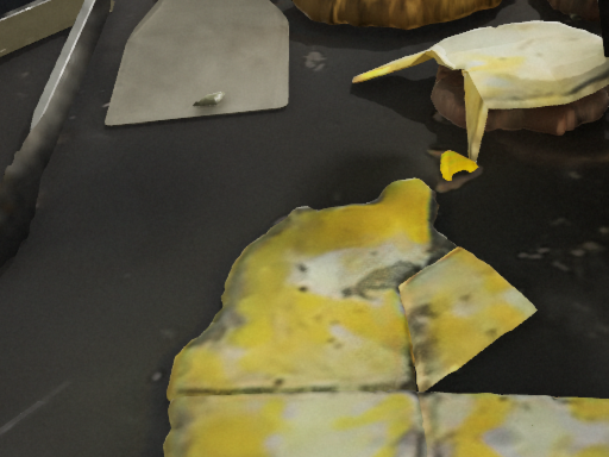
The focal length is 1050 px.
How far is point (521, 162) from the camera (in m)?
0.519
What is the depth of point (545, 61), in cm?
54.2
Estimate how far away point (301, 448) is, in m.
0.400
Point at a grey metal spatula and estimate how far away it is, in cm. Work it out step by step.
Position in the image: (219, 50)
Edge pixels: (121, 63), (289, 63)
Apparent size = 289 − 121 = 168 px
Real size ≈ 10.8 cm
Depth = focal length × real size ÷ apparent size = 1050 × 10.8 ÷ 168 = 67.5 cm
